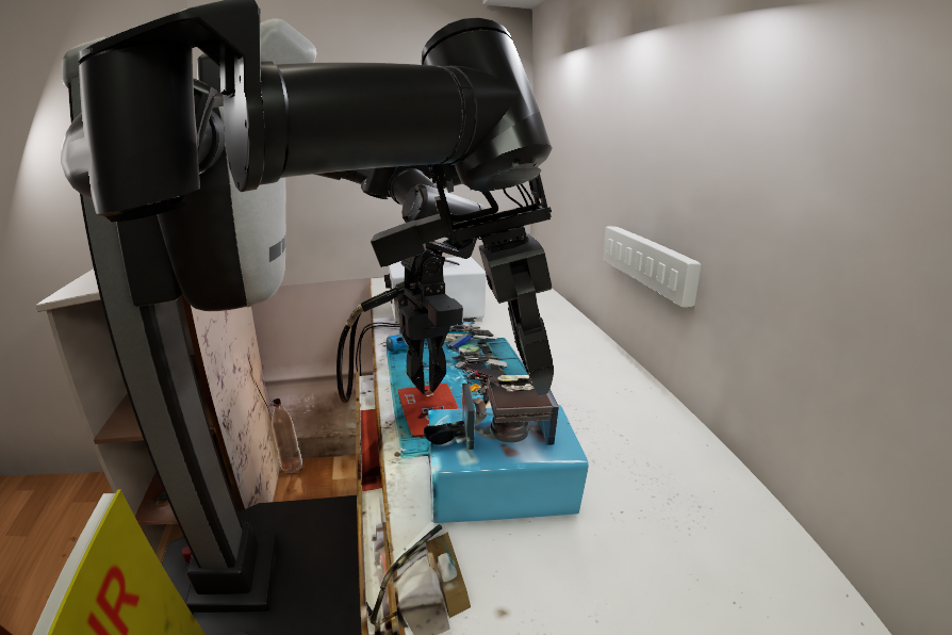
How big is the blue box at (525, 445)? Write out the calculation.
Real size ~ 20.9 cm
Opposite edges: (430, 453), (579, 442)
Apparent size = sqrt((579 - 430)**2 + (453 - 442)**2) = 149 px
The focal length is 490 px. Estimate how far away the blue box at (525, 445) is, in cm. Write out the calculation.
Distance = focal length * real size / apparent size = 490 * 20.9 / 149 = 68.7 cm
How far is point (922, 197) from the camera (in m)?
0.335
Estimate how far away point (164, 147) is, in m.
0.236
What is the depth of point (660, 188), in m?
0.900
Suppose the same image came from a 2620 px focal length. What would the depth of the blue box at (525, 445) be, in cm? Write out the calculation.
Distance = focal length * real size / apparent size = 2620 * 20.9 / 149 = 367.5 cm
